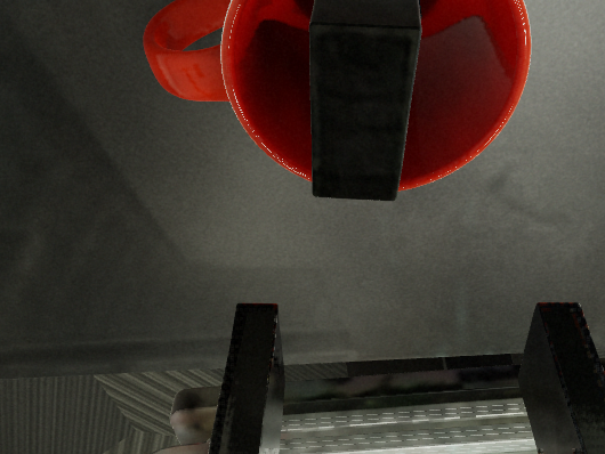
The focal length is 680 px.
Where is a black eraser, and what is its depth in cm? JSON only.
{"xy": [352, 106], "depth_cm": 17.5}
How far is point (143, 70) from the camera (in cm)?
31.7
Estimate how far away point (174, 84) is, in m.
0.225
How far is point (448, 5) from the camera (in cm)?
26.9
